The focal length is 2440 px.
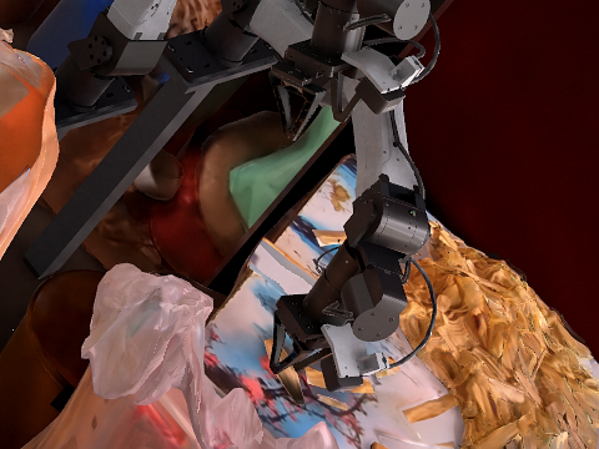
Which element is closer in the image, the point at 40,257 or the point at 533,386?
the point at 533,386

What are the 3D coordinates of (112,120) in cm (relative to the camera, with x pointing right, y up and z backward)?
(-28.5, 15.9, -372.6)

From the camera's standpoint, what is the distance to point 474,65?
3.274m

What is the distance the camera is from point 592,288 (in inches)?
135.62

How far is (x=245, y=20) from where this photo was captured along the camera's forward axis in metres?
3.193

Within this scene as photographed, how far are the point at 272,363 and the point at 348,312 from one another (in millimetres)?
197

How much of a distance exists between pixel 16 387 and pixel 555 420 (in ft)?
2.312

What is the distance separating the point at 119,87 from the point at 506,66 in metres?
0.533

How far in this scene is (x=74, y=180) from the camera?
3694 millimetres

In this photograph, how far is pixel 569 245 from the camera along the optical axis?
341.0 cm

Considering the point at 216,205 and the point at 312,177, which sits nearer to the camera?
the point at 312,177

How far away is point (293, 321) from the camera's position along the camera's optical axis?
2877mm

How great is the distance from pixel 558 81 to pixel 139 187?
0.749 meters

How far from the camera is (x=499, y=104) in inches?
129.95

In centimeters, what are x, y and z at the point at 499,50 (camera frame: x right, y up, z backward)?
(26.8, 23.3, -325.3)

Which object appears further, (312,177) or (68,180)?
(68,180)

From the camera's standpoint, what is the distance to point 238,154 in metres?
3.787
